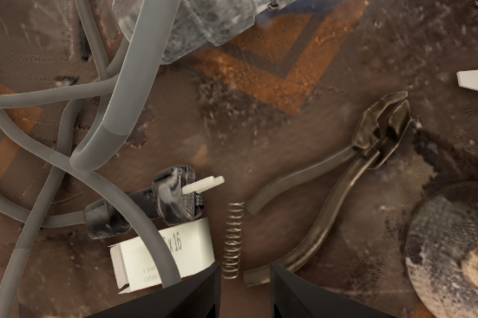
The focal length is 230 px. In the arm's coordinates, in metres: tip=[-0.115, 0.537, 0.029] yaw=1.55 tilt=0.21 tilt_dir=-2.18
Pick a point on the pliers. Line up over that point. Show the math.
Pliers: pixel (396, 130)
Where the gripper would land: (262, 237)
Offset right in the picture ≈ 0.077 m
Offset up in the picture ≈ 0.066 m
Picture right, in the arm's axes = (cos(yaw), sin(yaw)) = (cos(1.55), sin(1.55)) = (0.021, 1.000)
Picture up, in the arm's axes = (-sin(yaw), cos(yaw)) = (-1.000, 0.021)
Move = offset right * picture right + offset up * picture up = 0.077 * (0.021, 1.000) + 0.066 * (-1.000, 0.021) = (-0.064, 0.078) m
New position = tip + move = (-0.115, 0.537) + (-0.064, 0.078) = (-0.179, 0.615) m
Length of the move = sqrt((-0.064)^2 + 0.078^2) = 0.101 m
Lined up before moving (within 0.02 m)? 0.101 >= 0.02, so no
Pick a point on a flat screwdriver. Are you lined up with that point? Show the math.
Flat screwdriver: pixel (474, 83)
Where the gripper would land: (262, 237)
Offset right in the picture ≈ 0.121 m
Offset up in the picture ≈ 0.093 m
Picture right, in the arm's axes = (cos(yaw), sin(yaw)) = (cos(1.55), sin(1.55)) = (0.021, 1.000)
Picture up, in the arm's axes = (-sin(yaw), cos(yaw)) = (-1.000, 0.021)
Move = offset right * picture right + offset up * picture up = 0.121 * (0.021, 1.000) + 0.093 * (-1.000, 0.021) = (-0.090, 0.123) m
New position = tip + move = (-0.115, 0.537) + (-0.090, 0.123) = (-0.205, 0.660) m
Length of the move = sqrt((-0.090)^2 + 0.123^2) = 0.152 m
Lined up (within 0.02 m)? 0.152 >= 0.02, so no
